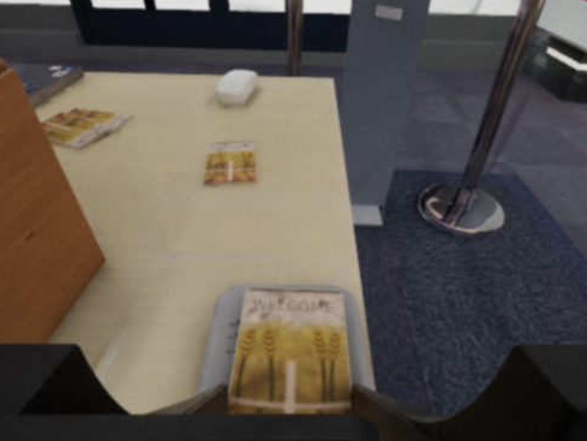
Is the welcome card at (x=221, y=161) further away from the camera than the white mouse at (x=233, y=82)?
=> nope
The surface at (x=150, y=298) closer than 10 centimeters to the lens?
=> nope
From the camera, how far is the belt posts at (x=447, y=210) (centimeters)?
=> 147.8 centimeters
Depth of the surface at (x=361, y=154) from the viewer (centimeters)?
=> 136.5 centimeters
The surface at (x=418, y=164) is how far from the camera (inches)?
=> 72.4 inches
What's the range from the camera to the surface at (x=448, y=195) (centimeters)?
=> 156.2 centimeters
